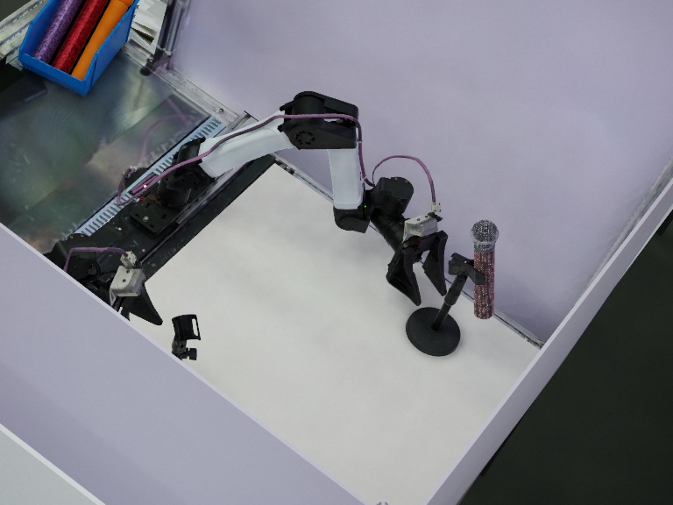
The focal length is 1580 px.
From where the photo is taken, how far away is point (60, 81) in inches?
127.34

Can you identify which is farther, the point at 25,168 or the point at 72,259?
the point at 25,168

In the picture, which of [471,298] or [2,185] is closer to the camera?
[2,185]

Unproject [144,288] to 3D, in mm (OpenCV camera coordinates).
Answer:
(-329, 62, 2704)

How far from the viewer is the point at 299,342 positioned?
3022 mm

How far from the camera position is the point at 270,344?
2.999m

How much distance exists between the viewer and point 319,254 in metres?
3.171

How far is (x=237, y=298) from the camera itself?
9.996ft

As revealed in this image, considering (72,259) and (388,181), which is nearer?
(72,259)

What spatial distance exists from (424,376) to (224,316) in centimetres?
40.3

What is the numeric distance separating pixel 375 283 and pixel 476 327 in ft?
0.721

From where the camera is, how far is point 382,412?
2972 mm

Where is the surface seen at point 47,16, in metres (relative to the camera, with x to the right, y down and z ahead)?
(-0.595, -0.487, 3.257)

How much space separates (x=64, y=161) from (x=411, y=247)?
2.339 feet

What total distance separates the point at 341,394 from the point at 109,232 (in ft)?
1.795

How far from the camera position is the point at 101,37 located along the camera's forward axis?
3.253 m

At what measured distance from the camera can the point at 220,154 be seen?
2.991m
